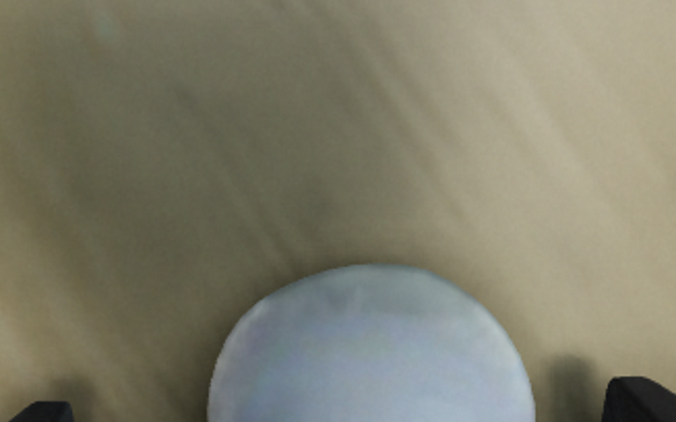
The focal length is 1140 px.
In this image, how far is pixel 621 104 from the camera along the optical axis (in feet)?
0.32

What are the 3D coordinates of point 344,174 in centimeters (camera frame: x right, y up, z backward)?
(0.1, 0.3, -9.8)

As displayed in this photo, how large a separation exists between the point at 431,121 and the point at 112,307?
3.2cm

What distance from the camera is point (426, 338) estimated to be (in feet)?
0.31

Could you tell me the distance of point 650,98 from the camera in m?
0.10

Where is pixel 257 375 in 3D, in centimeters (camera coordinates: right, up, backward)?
(-0.7, -1.4, -9.5)

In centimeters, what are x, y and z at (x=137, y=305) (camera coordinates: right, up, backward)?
(-1.7, -0.8, -9.9)

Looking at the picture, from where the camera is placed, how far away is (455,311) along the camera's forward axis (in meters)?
0.10

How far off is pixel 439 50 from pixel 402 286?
0.02 meters

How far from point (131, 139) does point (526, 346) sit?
0.127 ft

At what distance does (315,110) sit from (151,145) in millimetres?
14

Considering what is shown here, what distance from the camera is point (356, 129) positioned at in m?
0.10

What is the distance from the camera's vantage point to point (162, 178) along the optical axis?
0.10 metres

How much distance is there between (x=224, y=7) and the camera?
3.76 inches

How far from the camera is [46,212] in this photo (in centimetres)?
9.8

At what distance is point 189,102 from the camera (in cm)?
9.7
